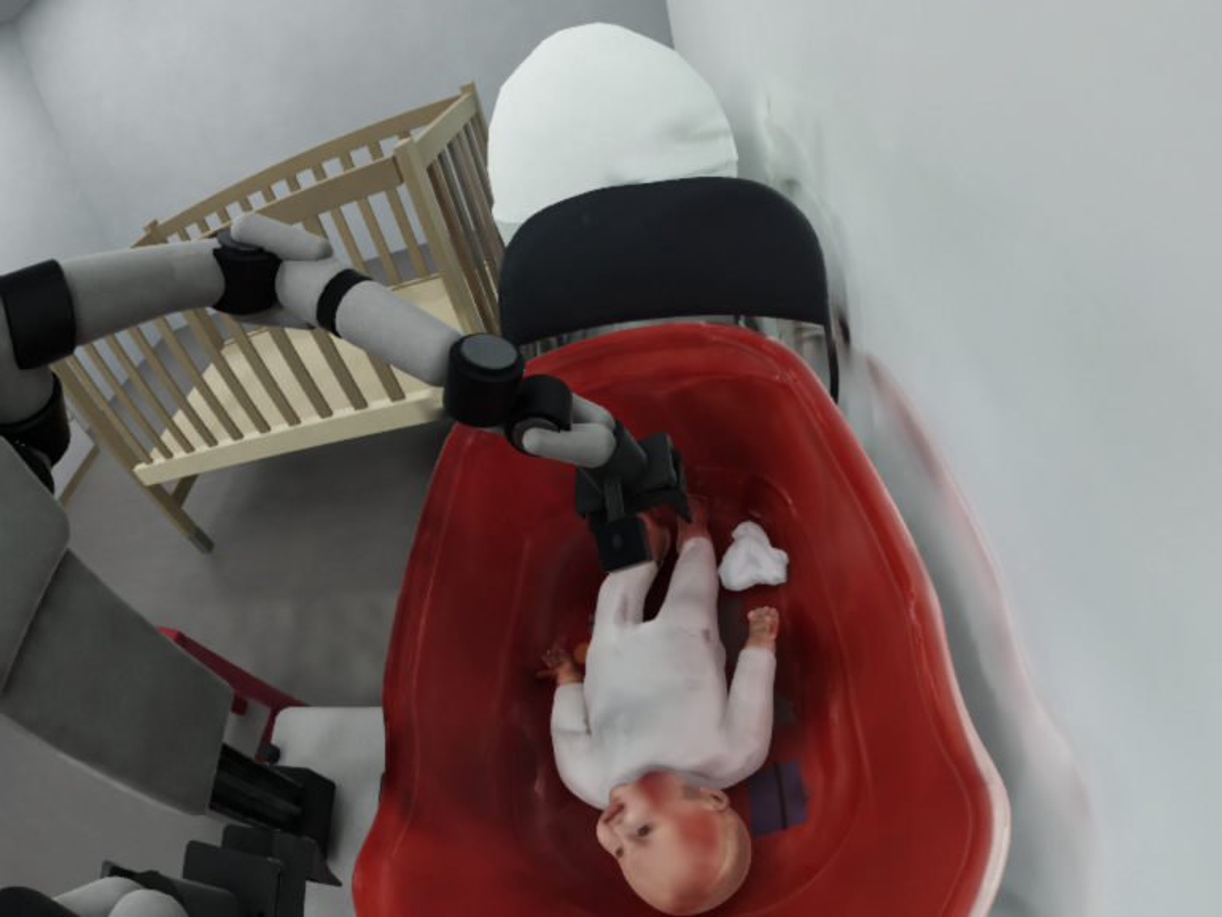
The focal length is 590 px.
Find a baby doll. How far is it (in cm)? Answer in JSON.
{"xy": [659, 766], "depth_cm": 47.7}
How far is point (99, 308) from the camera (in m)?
0.346
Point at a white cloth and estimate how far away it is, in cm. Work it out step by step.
Pixel: (743, 569)
Endpoints: (722, 559), (780, 549)
Size in pixels = √((780 - 722)² + (559 - 549)²) = 59 px
True size ≈ 7.2 cm
Depth = focal length · true size / size in pixels = 590 · 7.2 / 59 = 72.0 cm
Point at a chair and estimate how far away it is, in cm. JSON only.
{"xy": [673, 226], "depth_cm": 72.3}
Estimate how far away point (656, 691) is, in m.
0.529
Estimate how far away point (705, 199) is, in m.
0.709
